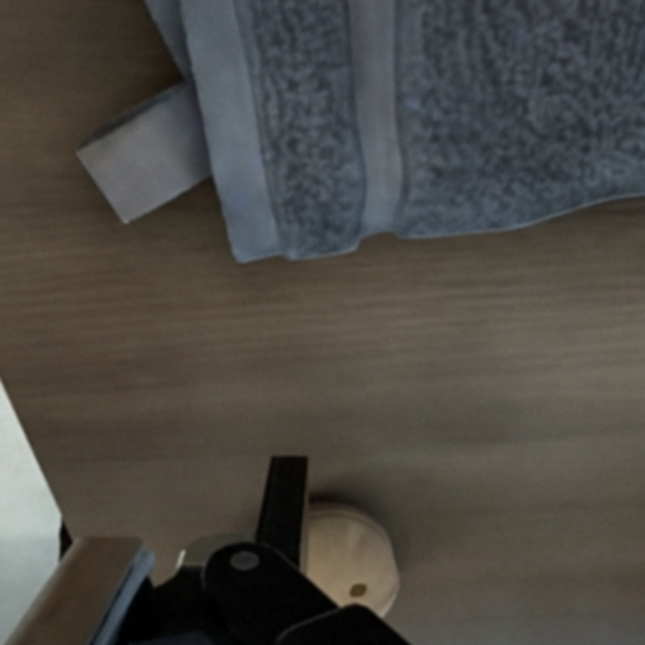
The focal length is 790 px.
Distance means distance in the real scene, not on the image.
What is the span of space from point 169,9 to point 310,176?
0.147ft

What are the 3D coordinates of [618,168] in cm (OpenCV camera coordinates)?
(5.9, -3.0, 16.1)

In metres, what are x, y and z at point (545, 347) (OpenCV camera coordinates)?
(0.061, 0.007, 0.217)

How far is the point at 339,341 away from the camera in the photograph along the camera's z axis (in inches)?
8.56

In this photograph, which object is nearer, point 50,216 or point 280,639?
point 280,639

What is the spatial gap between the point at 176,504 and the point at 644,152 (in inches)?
6.95

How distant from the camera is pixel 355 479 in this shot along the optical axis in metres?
0.250

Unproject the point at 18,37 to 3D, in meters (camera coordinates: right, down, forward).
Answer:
(-0.064, -0.059, 0.173)

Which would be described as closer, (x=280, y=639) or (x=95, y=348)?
(x=280, y=639)

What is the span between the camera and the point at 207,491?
0.834ft

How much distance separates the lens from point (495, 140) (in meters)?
0.156

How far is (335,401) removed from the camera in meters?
0.230

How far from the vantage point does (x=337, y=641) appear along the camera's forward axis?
86mm

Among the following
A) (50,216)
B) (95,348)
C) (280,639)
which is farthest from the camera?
(95,348)

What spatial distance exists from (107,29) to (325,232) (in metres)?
0.062

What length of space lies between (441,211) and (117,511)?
0.159m

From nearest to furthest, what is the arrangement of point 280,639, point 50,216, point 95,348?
1. point 280,639
2. point 50,216
3. point 95,348

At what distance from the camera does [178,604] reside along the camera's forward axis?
109 mm

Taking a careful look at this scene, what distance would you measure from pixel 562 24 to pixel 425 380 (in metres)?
0.107

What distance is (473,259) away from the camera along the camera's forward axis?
20.2cm

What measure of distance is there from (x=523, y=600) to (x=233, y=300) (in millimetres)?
166

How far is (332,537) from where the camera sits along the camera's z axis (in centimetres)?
23.0
